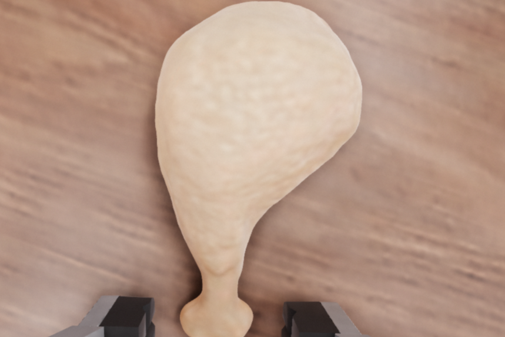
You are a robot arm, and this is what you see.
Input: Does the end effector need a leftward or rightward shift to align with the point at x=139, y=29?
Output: Left
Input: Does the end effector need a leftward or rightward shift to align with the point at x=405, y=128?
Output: Right
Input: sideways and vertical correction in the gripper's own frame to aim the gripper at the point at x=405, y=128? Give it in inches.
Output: Right 2.4 in / up 2.2 in
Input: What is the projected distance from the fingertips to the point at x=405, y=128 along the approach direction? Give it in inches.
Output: 0.7 in
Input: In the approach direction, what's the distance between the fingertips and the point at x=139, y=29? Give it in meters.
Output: 0.020 m
